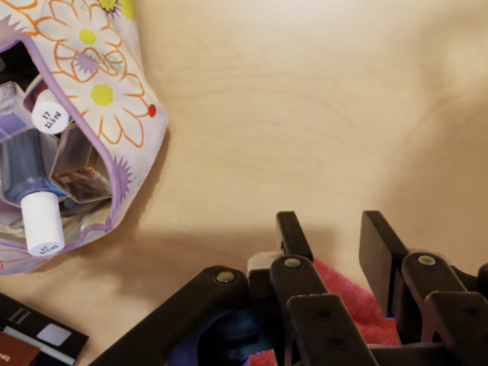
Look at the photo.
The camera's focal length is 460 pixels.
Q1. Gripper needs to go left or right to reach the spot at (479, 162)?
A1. right

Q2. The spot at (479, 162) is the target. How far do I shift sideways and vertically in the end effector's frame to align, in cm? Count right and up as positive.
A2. 13.3, -1.5

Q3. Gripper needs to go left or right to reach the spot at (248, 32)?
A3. left

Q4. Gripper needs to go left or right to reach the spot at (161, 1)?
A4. left

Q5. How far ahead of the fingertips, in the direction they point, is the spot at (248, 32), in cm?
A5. 15.6

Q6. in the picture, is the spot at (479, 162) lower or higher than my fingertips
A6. higher

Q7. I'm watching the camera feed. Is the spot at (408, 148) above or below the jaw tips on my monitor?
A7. above

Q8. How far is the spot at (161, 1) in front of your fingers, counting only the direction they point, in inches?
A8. 6.3

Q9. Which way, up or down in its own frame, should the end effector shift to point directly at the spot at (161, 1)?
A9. up

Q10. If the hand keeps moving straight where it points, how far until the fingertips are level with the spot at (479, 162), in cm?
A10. 14.3

